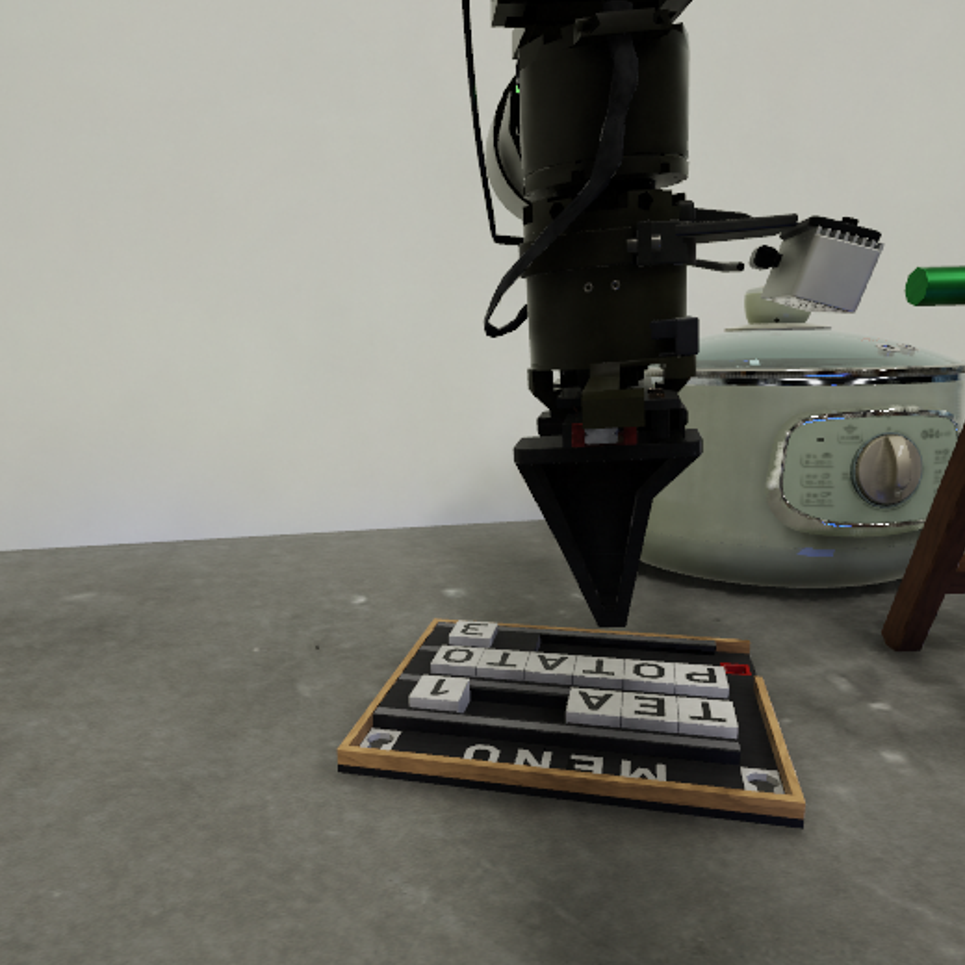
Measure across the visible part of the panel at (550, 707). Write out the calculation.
Physical size ~ 16.6 cm
Endpoints: (382, 687), (782, 735)
Size in the image = sqrt((782 - 382)**2 + (735 - 687)**2) = 403 px
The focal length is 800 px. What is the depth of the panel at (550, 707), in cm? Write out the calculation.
Distance = focal length * physical size / size in the image = 800 * 16.6 / 403 = 33.0 cm
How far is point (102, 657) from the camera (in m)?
0.43
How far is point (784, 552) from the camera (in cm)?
47.7
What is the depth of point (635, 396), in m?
0.22
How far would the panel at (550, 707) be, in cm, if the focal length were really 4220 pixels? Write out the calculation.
Distance = focal length * physical size / size in the image = 4220 * 16.6 / 403 = 173.8 cm
